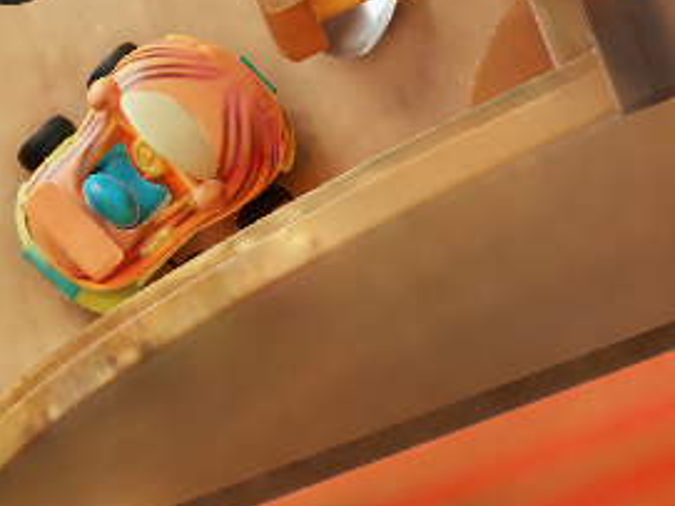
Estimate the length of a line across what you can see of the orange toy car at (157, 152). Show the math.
Real size ≈ 12.2 cm
Opposite edges: (20, 235), (271, 84)
Size in pixels = √((271 − 20)² + (235 − 84)²) = 293 px
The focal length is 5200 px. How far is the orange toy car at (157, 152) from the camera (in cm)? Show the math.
Distance = focal length × real size / size in pixels = 5200 × 12.2 / 293 = 216.5 cm
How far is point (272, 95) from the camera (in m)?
2.165
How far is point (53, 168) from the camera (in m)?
2.159
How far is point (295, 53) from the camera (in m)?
2.042
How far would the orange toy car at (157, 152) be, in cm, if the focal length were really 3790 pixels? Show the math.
Distance = focal length × real size / size in pixels = 3790 × 12.2 / 293 = 157.8 cm
